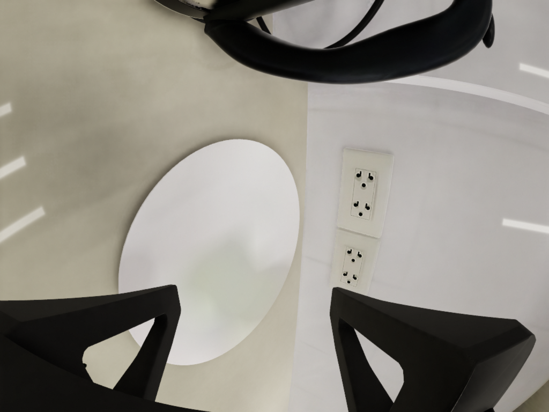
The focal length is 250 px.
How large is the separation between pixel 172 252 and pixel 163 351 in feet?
0.47

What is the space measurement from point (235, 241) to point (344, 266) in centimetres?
19.8

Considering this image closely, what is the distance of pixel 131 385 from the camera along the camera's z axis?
0.196ft

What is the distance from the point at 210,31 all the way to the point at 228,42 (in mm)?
22

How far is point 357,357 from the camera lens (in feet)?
0.24

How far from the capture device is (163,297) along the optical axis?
0.08m

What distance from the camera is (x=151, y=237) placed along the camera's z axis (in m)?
0.19

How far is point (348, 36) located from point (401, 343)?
0.22 metres

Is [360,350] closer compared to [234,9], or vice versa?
[360,350]

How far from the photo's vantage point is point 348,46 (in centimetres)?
11.1

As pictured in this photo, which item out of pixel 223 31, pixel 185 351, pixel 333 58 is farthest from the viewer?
pixel 185 351

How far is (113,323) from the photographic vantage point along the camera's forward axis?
52 mm

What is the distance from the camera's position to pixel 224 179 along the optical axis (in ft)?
0.80

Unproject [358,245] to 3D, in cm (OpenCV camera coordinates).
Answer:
(12.7, 5.9, 35.8)

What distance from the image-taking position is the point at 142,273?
18.3 cm

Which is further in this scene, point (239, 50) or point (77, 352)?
point (239, 50)

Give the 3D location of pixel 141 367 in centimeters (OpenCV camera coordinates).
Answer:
(-4.7, 5.7, 6.7)
